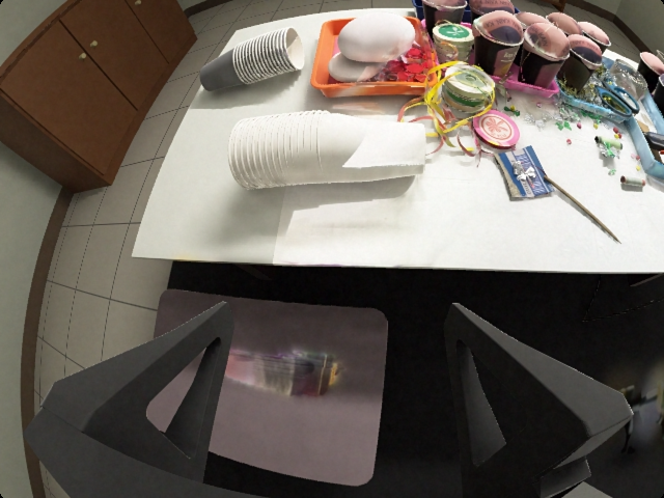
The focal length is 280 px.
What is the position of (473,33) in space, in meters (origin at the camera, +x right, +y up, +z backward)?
(0.205, 0.311, -0.292)

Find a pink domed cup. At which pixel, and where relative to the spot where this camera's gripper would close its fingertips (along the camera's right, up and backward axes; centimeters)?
(533, 74), offset (30.3, 29.2, -18.6)

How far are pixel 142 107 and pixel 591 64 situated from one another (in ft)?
5.58

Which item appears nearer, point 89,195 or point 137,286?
point 137,286

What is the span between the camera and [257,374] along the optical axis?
0.44 m

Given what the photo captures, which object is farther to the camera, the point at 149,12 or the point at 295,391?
the point at 149,12

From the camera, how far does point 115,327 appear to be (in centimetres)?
76.4

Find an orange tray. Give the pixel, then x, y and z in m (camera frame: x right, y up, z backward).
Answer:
(333,89), at (0.002, 0.223, -0.355)

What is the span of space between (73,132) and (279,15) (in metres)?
1.32

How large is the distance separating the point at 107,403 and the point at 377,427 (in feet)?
1.43

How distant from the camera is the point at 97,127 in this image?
0.86m

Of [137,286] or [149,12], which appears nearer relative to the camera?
[137,286]

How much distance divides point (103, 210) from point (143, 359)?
1.35 m

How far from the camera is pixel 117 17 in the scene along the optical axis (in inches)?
29.57

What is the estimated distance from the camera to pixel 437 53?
0.36m

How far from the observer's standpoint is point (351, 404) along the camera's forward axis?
40.1 cm

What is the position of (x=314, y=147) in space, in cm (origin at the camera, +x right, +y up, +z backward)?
(-1.7, 9.8, -26.3)

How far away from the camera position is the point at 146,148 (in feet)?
3.42

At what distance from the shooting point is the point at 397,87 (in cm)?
33.9
